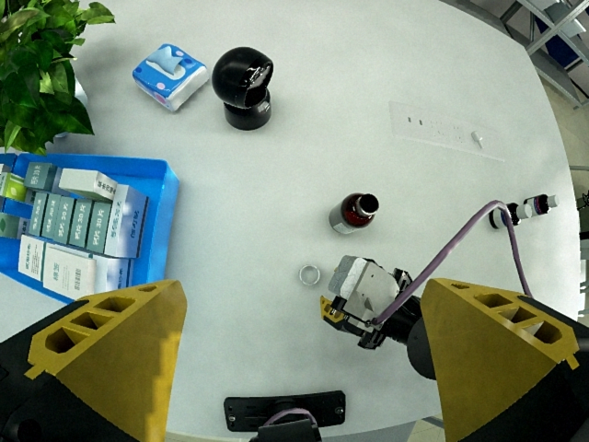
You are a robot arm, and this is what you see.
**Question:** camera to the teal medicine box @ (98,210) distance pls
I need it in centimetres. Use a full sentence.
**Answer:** From where the picture was taken, the teal medicine box @ (98,210) is about 29.7 cm away.

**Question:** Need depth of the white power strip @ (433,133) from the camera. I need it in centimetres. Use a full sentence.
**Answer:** The distance between the lens and the white power strip @ (433,133) is 45.9 cm.

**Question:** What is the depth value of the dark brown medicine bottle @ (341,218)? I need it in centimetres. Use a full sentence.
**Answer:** From the viewpoint of this photo, the dark brown medicine bottle @ (341,218) is 33.9 cm away.

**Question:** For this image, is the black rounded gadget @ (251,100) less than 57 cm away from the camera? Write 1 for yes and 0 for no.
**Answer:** 1

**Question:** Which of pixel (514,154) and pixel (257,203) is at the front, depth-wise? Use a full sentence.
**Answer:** In the depth comparison of pixel (514,154) and pixel (257,203), the closer one is pixel (257,203).

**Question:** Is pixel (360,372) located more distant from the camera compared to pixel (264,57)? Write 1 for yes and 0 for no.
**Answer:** 1

